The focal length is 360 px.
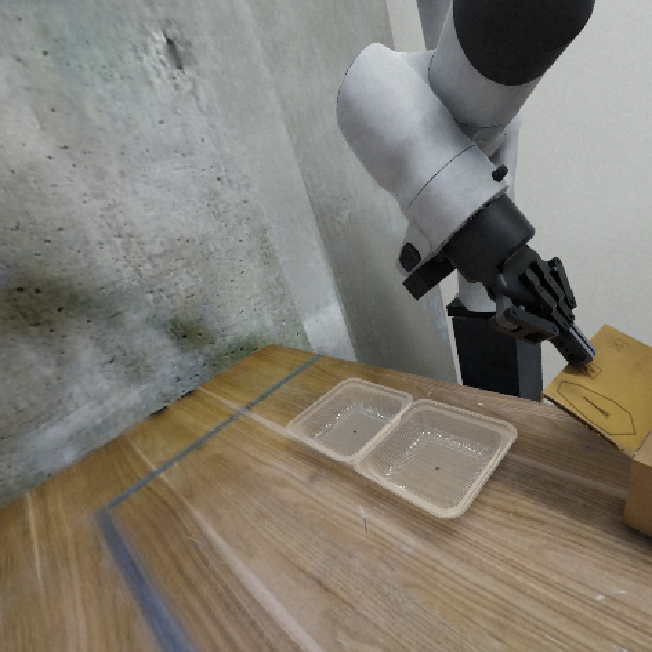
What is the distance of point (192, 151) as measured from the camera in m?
0.852

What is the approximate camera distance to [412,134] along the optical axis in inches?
12.41

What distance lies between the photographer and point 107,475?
65.2 cm

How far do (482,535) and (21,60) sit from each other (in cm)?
97.1

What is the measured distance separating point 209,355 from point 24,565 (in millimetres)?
482

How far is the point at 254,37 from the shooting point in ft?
3.053

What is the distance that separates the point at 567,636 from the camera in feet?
0.772

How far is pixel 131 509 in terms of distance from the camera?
54.6 centimetres

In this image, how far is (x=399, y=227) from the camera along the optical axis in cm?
131.7

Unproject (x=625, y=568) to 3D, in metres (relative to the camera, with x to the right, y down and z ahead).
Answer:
(0.251, 0.204, 0.260)

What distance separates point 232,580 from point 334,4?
1.354 meters

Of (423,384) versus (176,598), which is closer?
(176,598)

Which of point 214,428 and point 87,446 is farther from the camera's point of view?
point 87,446

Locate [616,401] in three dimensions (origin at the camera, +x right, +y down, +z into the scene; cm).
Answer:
(26.6, 7.0, 29.7)

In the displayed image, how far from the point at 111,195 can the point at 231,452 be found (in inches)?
21.57

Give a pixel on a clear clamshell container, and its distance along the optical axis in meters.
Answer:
[438,430], 0.468 meters

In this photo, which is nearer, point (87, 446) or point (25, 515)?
point (25, 515)

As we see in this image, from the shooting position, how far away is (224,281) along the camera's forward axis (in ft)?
2.986
